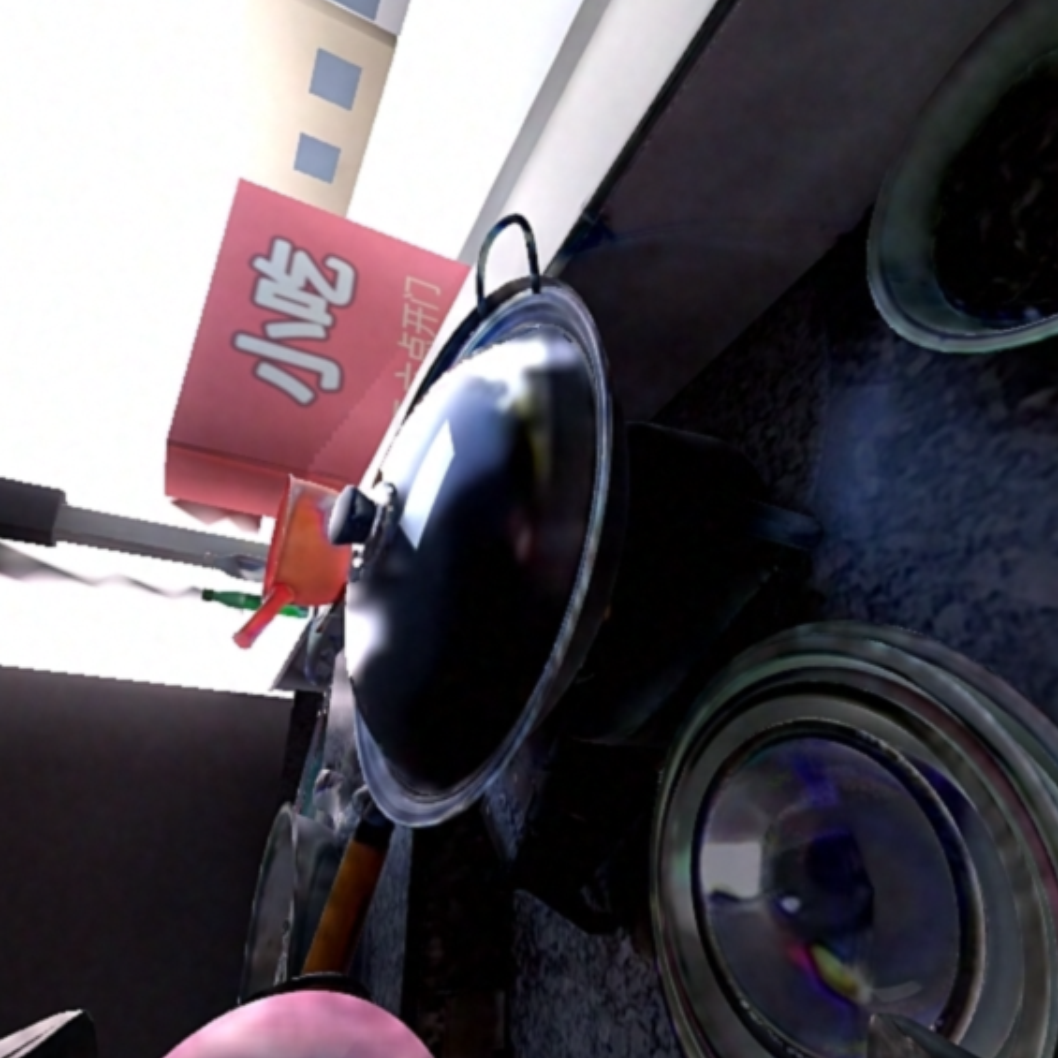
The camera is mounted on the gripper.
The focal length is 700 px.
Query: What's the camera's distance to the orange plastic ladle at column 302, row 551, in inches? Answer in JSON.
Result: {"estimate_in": 38.5}
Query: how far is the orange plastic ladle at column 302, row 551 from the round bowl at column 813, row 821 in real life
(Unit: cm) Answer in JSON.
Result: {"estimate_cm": 78.0}
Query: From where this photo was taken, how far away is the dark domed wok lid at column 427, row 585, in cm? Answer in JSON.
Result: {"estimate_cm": 38.9}
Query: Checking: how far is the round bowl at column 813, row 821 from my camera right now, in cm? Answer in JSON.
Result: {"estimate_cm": 36.5}
